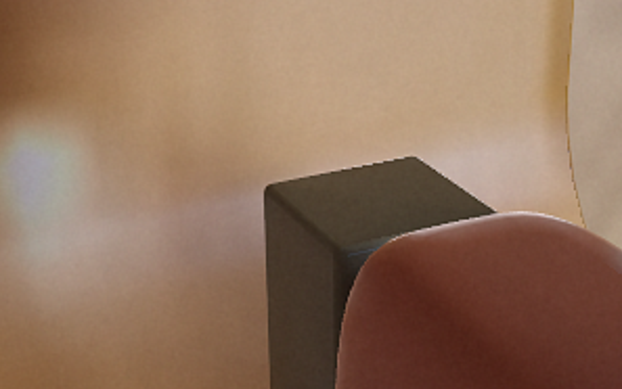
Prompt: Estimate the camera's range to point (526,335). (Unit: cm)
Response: 24.9 cm

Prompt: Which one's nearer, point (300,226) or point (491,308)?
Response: point (491,308)

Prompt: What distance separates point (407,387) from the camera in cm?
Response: 26.5 cm

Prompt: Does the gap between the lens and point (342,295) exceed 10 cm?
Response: yes

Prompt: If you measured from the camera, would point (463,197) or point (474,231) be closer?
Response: point (474,231)

